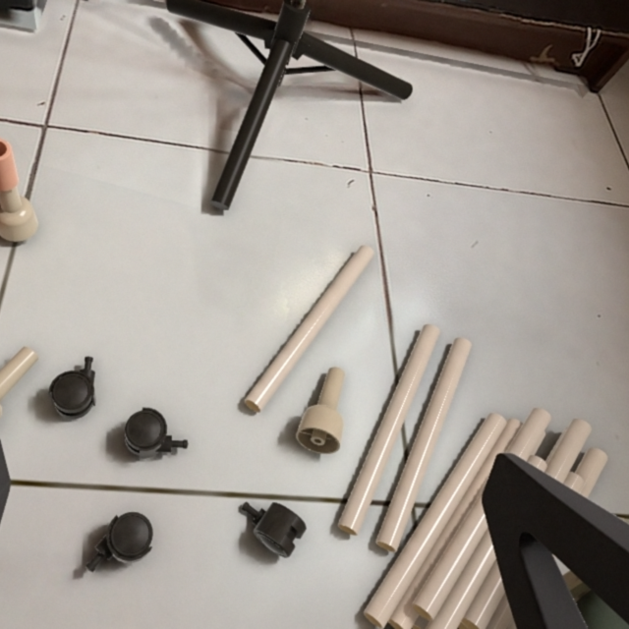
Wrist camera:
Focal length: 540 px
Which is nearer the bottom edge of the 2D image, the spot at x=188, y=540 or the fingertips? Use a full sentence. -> The spot at x=188, y=540 is closer to the bottom edge than the fingertips.
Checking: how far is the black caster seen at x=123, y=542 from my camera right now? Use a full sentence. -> Looking through the camera, the black caster seen at x=123, y=542 is about 42.3 centimetres away.
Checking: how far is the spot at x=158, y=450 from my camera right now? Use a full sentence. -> Looking through the camera, the spot at x=158, y=450 is about 47.3 centimetres away.
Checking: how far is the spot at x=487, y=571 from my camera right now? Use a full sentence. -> Looking through the camera, the spot at x=487, y=571 is about 46.1 centimetres away.
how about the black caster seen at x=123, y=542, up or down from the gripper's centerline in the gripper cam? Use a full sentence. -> For the fingers to point right at the black caster seen at x=123, y=542, the wrist-cam view says move down.
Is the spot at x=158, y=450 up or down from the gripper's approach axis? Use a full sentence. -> To aim directly at the spot at x=158, y=450, the end effector must shift, in its own frame, down.
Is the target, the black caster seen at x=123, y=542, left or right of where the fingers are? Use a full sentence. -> Relative to the gripper, the black caster seen at x=123, y=542 is on the left.
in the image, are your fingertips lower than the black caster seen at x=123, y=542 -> No.
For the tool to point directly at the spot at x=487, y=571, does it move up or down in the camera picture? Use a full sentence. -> Per the wrist feed, pointing the jaws at the spot at x=487, y=571 needs a move down.
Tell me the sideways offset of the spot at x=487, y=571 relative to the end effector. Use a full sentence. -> Compared with the fingertips, the spot at x=487, y=571 sits off to the side by 20.9 centimetres right.
